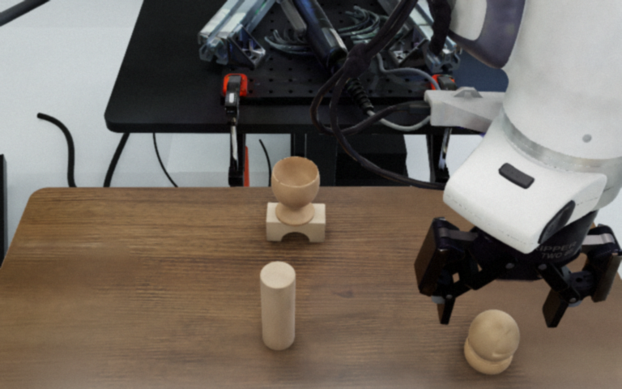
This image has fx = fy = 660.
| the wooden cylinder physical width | 1.1 inches |
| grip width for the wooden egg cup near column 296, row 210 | 1.7 inches |
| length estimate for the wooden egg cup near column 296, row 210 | 2.8 inches |
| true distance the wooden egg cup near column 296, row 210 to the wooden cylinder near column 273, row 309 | 5.6 inches |
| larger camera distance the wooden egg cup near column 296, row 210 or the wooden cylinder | the wooden egg cup |
